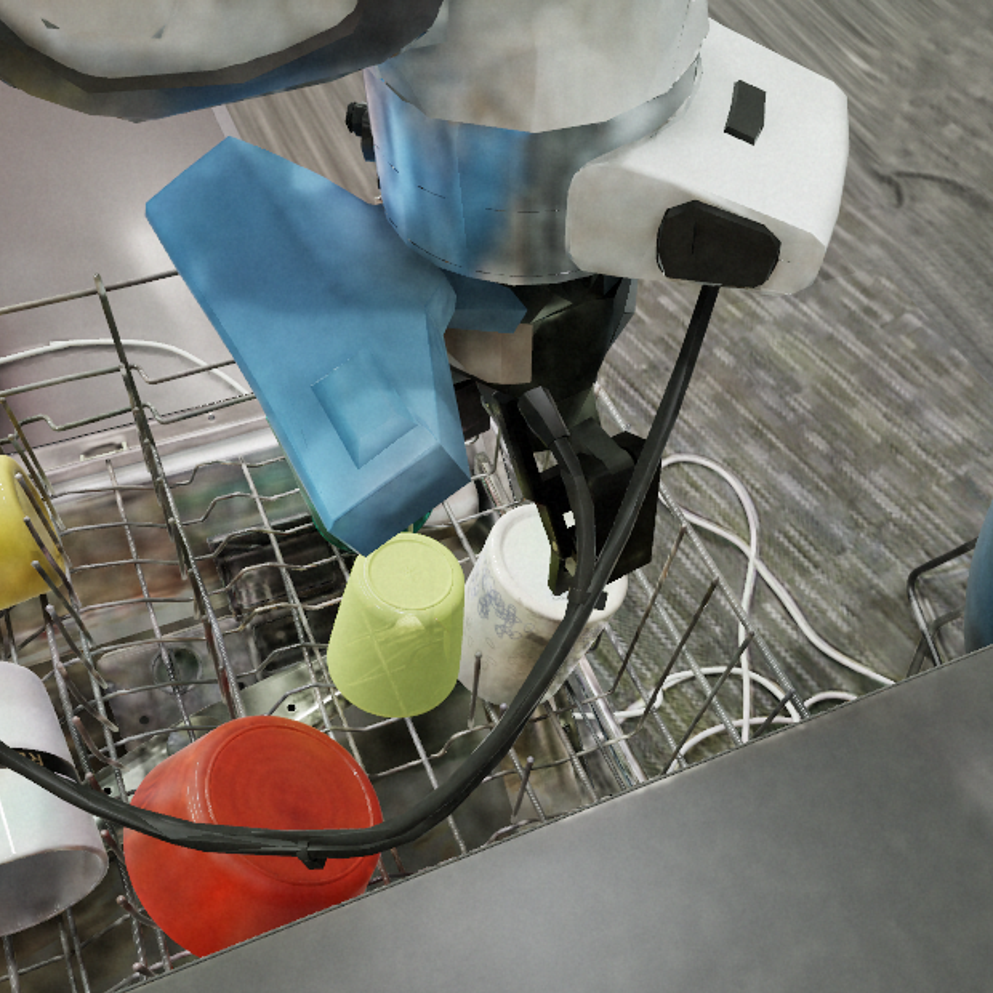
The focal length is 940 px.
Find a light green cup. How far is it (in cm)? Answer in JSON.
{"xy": [415, 646], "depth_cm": 47.5}
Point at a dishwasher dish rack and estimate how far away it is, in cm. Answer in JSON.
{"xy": [292, 700], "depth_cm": 59.1}
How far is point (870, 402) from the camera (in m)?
1.577
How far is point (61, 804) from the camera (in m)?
0.449
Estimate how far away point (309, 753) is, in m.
0.449
